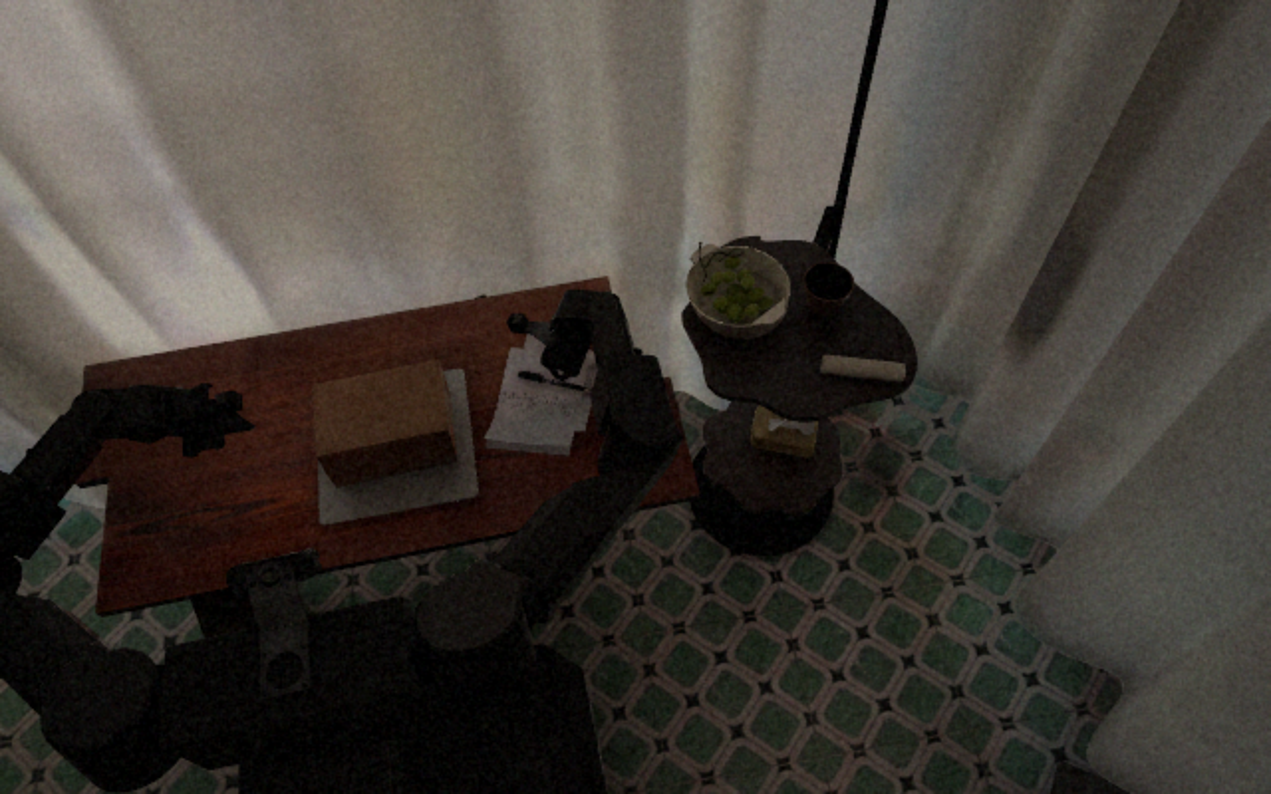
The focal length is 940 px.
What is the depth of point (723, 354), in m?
1.562
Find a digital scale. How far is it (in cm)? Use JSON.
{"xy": [404, 493], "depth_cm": 156.9}
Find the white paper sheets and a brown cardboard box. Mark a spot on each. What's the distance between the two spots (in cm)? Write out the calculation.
White paper sheets: pixel (549, 419), depth ≈ 165.9 cm
Brown cardboard box: pixel (374, 411), depth ≈ 152.1 cm
Gap in the image plane ≈ 27.1 cm
Depth gap = 165.9 − 152.1 = 13.8 cm
Distance = √(gap in the image plane² + depth gap²) = √(27.1² + 13.8²) = 30.4 cm
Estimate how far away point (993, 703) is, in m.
1.867
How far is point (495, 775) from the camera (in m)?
1.589
